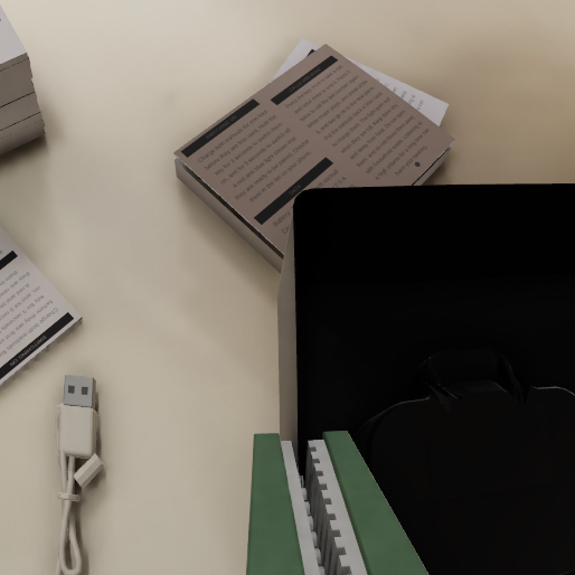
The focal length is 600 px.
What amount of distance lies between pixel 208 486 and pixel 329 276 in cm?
7.3

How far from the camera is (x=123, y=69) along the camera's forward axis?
229 mm

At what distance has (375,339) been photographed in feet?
0.51

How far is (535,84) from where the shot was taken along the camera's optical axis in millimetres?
249

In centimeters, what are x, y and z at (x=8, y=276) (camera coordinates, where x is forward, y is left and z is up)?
(18.6, 9.4, 0.2)

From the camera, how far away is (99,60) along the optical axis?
0.755 ft

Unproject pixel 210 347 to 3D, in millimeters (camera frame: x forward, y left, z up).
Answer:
(188, 24, -19)

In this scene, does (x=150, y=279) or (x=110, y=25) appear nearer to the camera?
(x=150, y=279)

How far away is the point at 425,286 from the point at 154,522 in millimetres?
103

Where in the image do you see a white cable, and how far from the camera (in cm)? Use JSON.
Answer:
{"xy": [78, 436], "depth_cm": 16.5}

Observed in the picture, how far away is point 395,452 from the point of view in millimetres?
125

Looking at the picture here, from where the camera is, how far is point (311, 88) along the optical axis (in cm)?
21.3

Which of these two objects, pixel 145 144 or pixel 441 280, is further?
pixel 145 144

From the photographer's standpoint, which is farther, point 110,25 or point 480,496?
point 110,25

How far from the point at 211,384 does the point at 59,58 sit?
0.15m

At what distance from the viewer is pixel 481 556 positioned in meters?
0.12

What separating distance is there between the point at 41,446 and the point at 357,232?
116mm

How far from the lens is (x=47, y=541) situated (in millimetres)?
158
